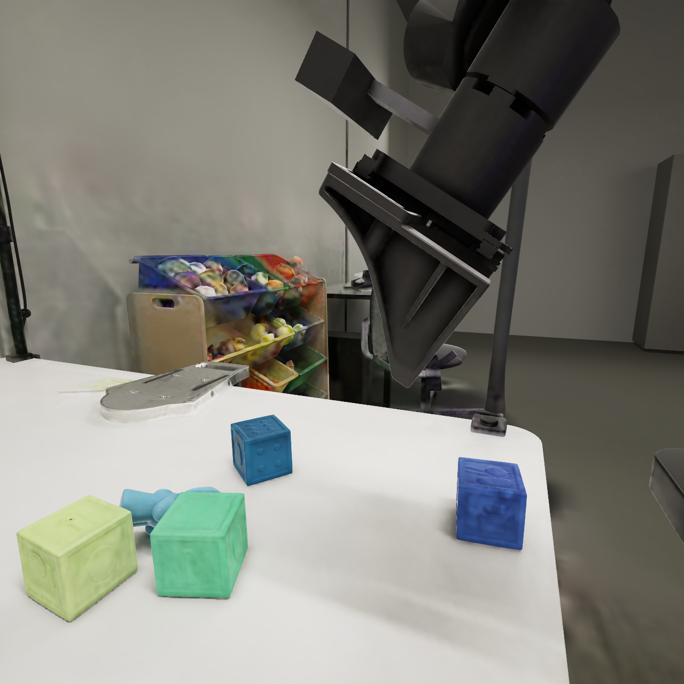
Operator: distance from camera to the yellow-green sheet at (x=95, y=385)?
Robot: 79.5 centimeters
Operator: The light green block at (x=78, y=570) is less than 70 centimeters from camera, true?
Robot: yes
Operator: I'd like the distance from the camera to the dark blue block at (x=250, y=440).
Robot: 44.1 centimeters
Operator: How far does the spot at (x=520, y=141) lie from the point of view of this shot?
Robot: 21.3 centimeters
